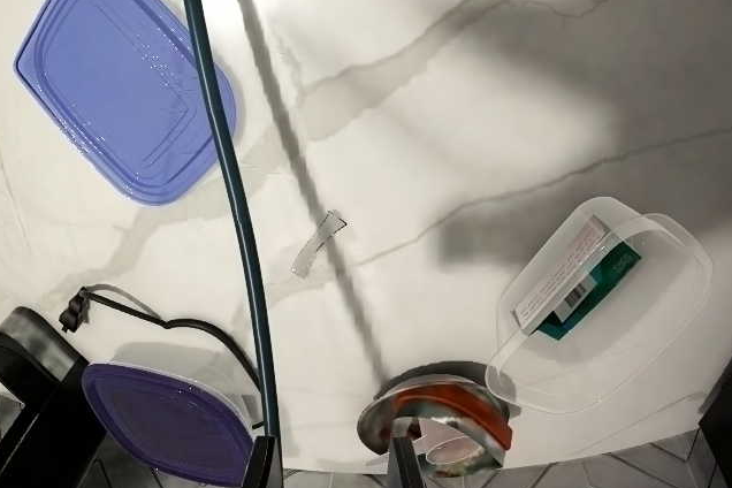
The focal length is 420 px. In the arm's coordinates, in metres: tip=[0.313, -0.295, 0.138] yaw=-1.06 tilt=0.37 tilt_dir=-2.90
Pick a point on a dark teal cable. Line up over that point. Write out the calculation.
Dark teal cable: pixel (268, 396)
Spot straight below the gripper: (361, 211)
Gap right in the image ≈ -0.041 m
Gap up in the image ≈ -0.054 m
Image right, in the arm's axes = (cos(yaw), sin(yaw)) = (cos(-1.06), sin(-1.06)) = (0.489, -0.872)
Image up, in the arm's axes = (-sin(yaw), cos(yaw)) = (0.872, 0.489)
Move = gap right × image right + gap up × image up = -0.041 × (0.489, -0.872) + (-0.054) × (0.872, 0.489) = (-0.067, 0.009) m
Target = tip + move = (0.313, -0.295) + (-0.067, 0.009) = (0.246, -0.286) m
Length of the move = √((-0.067)² + 0.009²) = 0.068 m
Lined up already (within 0.02 m)? 0.068 ≥ 0.02, so no
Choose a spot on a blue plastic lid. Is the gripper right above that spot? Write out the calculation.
Blue plastic lid: pixel (166, 157)
Spot straight below the gripper: (361, 211)
Gap right in the image ≈ -0.125 m
Gap up in the image ≈ 0.036 m
Image right, in the arm's axes = (cos(yaw), sin(yaw)) = (cos(-1.06), sin(-1.06)) = (0.489, -0.872)
Image up, in the arm's axes = (-sin(yaw), cos(yaw)) = (0.872, 0.489)
Move = gap right × image right + gap up × image up = -0.125 × (0.489, -0.872) + 0.036 × (0.872, 0.489) = (-0.030, 0.127) m
Target = tip + move = (0.313, -0.295) + (-0.030, 0.127) = (0.283, -0.168) m
Length of the move = √((-0.030)² + 0.127²) = 0.130 m
Lined up (within 0.02 m)? 0.130 ≥ 0.02, so no
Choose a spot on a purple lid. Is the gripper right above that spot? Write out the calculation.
Purple lid: pixel (216, 440)
Spot straight below the gripper: (361, 211)
Gap right in the image ≈ -0.115 m
Gap up in the image ≈ -0.208 m
Image right, in the arm's axes = (cos(yaw), sin(yaw)) = (cos(-1.06), sin(-1.06)) = (0.489, -0.872)
Image up, in the arm's axes = (-sin(yaw), cos(yaw)) = (0.872, 0.489)
Move = gap right × image right + gap up × image up = -0.115 × (0.489, -0.872) + (-0.208) × (0.872, 0.489) = (-0.238, -0.001) m
Target = tip + move = (0.313, -0.295) + (-0.238, -0.001) = (0.075, -0.296) m
Length of the move = √((-0.238)² + (-0.001)²) = 0.238 m
Lined up (within 0.02 m)? 0.238 ≥ 0.02, so no
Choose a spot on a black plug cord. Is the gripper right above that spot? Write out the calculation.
Black plug cord: pixel (67, 318)
Spot straight below the gripper: (361, 211)
Gap right in the image ≈ -0.264 m
Gap up in the image ≈ -0.120 m
Image right, in the arm's axes = (cos(yaw), sin(yaw)) = (cos(-1.06), sin(-1.06)) = (0.489, -0.872)
Image up, in the arm's axes = (-sin(yaw), cos(yaw)) = (0.872, 0.489)
Move = gap right × image right + gap up × image up = -0.264 × (0.489, -0.872) + (-0.120) × (0.872, 0.489) = (-0.234, 0.172) m
Target = tip + move = (0.313, -0.295) + (-0.234, 0.172) = (0.079, -0.123) m
Length of the move = √((-0.234)² + 0.172²) = 0.290 m
Lined up (within 0.02 m)? 0.290 ≥ 0.02, so no
